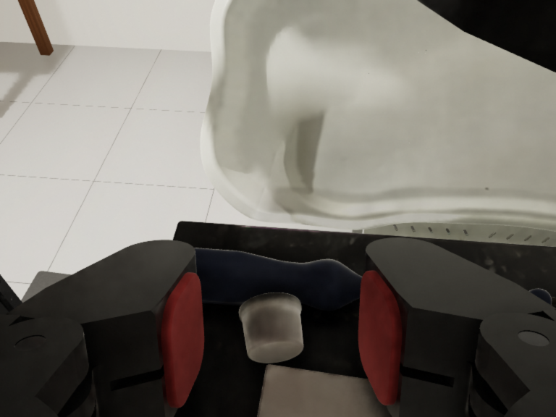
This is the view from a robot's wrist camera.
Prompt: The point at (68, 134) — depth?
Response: 190.1 cm.

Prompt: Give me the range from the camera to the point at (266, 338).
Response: 16.2 cm.

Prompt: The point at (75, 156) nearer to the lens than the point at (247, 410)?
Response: No.

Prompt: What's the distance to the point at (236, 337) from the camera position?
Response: 18.6 cm.

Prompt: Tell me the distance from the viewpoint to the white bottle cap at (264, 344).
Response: 16.2 cm.

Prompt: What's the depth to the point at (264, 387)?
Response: 15.4 cm.

